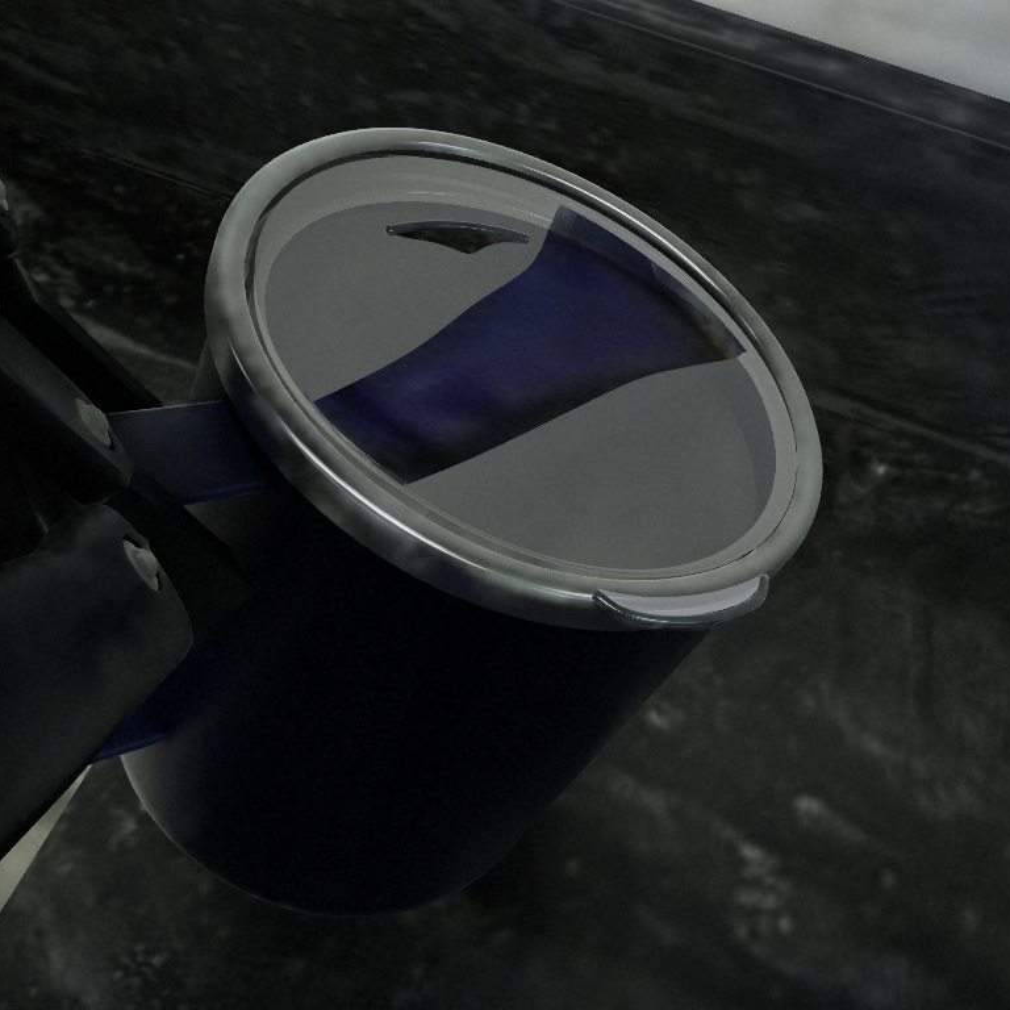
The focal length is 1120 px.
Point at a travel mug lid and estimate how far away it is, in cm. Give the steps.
Location: (500, 404)
Edge pixels: (226, 213), (793, 553)
Size in pixels = √((793 − 226)² + (553 − 213)²) = 661 px
Real size ≈ 8.6 cm
Depth = focal length × real size ÷ size in pixels = 1120 × 8.6 ÷ 661 = 14.6 cm
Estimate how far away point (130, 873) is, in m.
0.239
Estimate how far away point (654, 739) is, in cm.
27.3
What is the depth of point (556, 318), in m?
0.171
